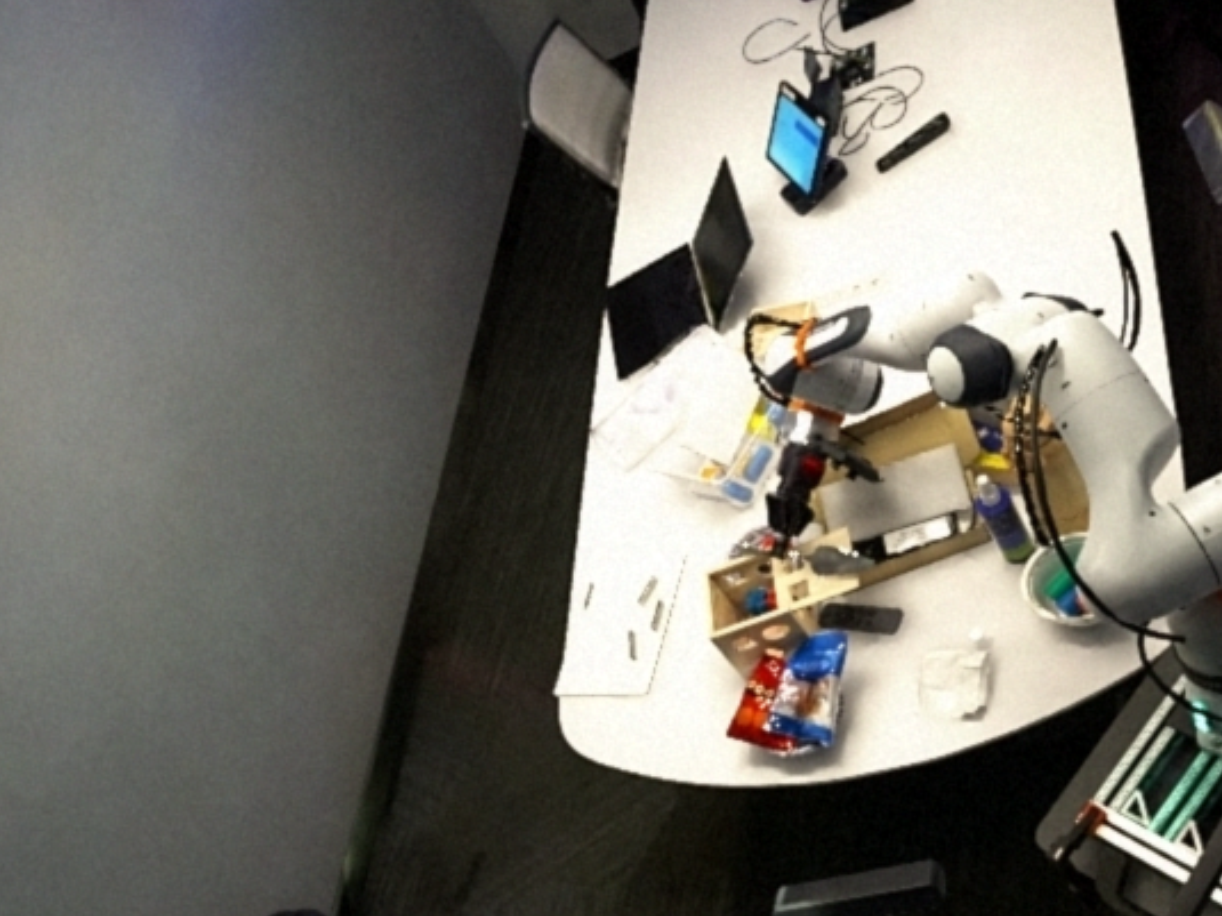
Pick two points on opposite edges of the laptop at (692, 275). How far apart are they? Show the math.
Real size ≈ 42.5 cm
Edges: (614, 363), (746, 217)
Apparent size = √((746 − 614)² + (363 − 217)²) = 197 px
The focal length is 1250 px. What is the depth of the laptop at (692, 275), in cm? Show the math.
Distance = focal length × real size / apparent size = 1250 × 42.5 / 197 = 269.7 cm
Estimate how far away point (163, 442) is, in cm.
311.9
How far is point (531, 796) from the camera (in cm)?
326.0
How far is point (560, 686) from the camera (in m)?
2.307
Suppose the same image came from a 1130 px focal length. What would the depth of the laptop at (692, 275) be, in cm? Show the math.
Distance = focal length × real size / apparent size = 1130 × 42.5 / 197 = 243.8 cm
